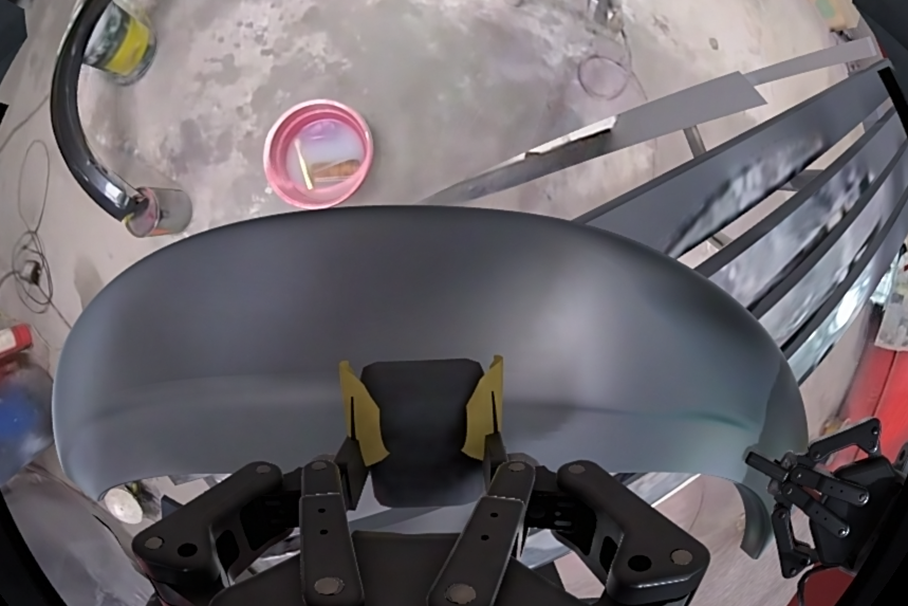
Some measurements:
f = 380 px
fingertips—the slatted metal stand @ 790,285 distance?
35.0 centimetres
